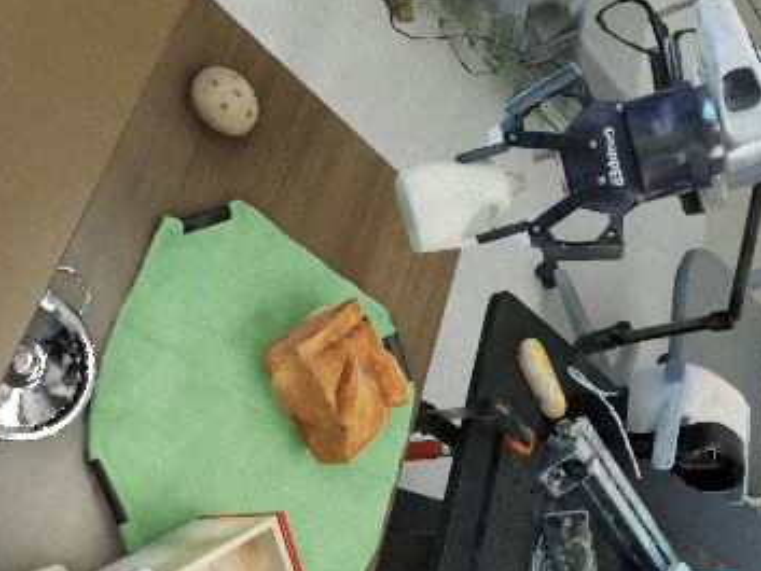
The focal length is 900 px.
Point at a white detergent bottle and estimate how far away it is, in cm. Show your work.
Pixel: (438, 214)
Edges: (401, 211), (516, 195)
Apparent span = sqrt((516 - 401)^2 + (211 - 195)^2) = 116 px
True span: about 8.9 cm
Distance = focal length * true span / apparent span = 900 * 8.9 / 116 = 69.1 cm
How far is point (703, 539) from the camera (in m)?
1.28
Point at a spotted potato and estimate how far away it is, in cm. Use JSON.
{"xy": [236, 108], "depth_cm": 70.0}
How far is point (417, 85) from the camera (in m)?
2.02
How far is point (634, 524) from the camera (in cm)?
104.0
